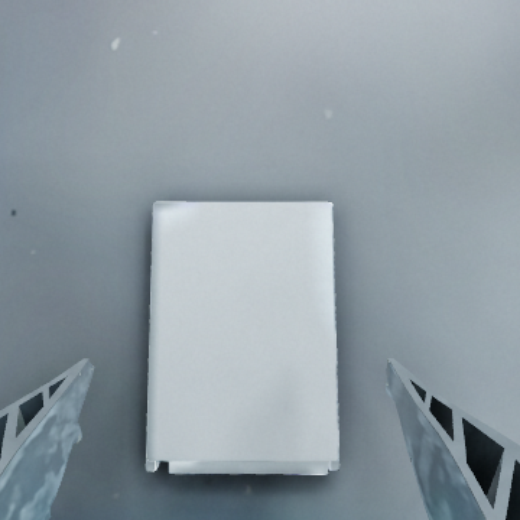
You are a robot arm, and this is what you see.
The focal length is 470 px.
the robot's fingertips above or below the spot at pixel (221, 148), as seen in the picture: below
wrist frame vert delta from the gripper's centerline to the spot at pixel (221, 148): 4.4 cm up
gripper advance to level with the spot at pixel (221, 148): 9.0 cm
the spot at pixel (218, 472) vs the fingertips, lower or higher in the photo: lower
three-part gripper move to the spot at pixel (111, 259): 5.3 cm to the left, 0.6 cm up and 6.4 cm forward
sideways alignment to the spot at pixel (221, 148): 0.9 cm to the left
